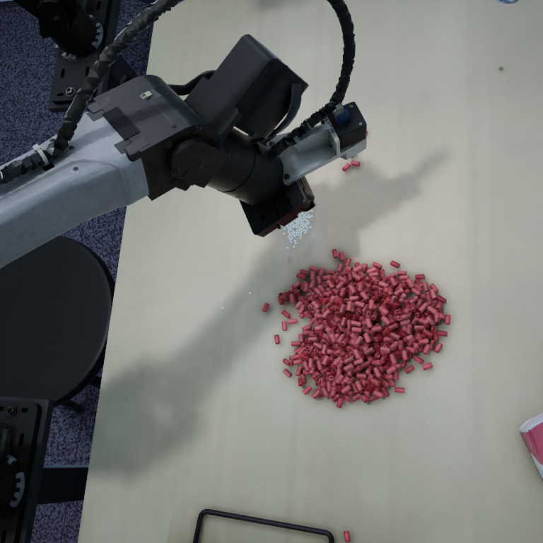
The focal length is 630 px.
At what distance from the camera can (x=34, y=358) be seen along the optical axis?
3.761 feet

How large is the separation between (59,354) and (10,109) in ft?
3.617

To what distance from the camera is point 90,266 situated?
117.0cm

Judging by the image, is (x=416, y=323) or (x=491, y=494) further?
(x=416, y=323)

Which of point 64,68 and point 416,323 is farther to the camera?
point 64,68

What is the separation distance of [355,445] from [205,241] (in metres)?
0.305

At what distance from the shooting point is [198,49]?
0.879 meters

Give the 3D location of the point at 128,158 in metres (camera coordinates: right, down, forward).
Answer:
(-0.101, -0.080, 0.446)

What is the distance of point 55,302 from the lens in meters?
1.168

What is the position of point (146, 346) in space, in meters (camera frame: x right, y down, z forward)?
(-0.153, 0.092, 0.773)

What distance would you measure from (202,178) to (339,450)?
0.343 meters

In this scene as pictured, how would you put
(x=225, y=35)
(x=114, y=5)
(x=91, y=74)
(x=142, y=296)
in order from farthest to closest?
1. (x=114, y=5)
2. (x=225, y=35)
3. (x=142, y=296)
4. (x=91, y=74)

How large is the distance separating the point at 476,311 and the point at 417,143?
214mm

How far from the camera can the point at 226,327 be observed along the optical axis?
752 millimetres

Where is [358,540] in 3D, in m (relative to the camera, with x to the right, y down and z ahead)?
(0.089, 0.276, 0.649)

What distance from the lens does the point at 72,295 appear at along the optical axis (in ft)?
3.814

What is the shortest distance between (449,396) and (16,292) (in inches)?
33.84

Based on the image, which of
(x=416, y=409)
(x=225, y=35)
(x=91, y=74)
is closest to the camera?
(x=91, y=74)

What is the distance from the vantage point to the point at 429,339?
26.84 inches

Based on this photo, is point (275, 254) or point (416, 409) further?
point (275, 254)

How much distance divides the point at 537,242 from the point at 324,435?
31.2 centimetres

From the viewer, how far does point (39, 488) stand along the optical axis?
798 mm

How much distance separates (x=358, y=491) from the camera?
2.174ft
